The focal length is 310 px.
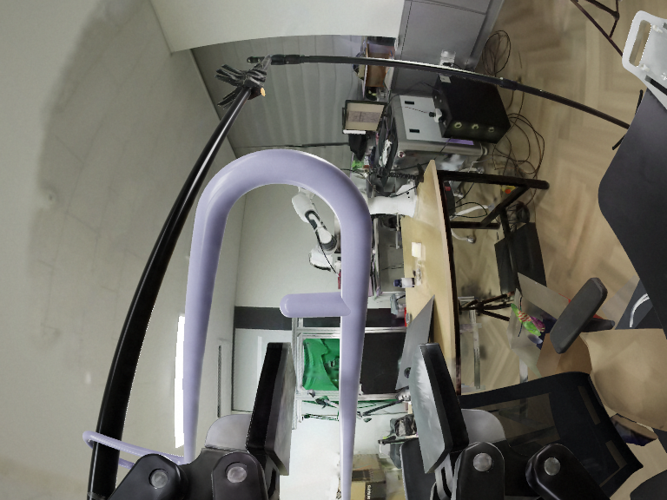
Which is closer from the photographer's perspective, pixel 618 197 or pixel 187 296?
pixel 187 296

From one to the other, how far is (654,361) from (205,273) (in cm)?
93.9

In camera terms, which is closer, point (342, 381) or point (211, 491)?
point (211, 491)

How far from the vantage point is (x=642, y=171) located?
0.348 meters

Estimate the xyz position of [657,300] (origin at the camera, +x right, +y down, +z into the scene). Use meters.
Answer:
(0.563, 0.088, 0.317)

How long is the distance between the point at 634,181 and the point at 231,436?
26.99 inches

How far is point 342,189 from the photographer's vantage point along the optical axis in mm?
57

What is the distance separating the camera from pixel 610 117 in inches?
30.04

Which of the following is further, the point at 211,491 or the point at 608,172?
the point at 608,172

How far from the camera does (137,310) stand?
22.6cm

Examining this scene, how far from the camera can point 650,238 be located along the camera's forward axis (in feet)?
1.114

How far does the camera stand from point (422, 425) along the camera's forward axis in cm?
7.9

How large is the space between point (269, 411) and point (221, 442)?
0.051ft

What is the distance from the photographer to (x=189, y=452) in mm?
124

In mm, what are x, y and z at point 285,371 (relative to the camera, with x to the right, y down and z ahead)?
(-13, 34, 81)

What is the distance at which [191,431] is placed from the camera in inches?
4.37

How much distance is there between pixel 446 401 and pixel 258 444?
49 millimetres
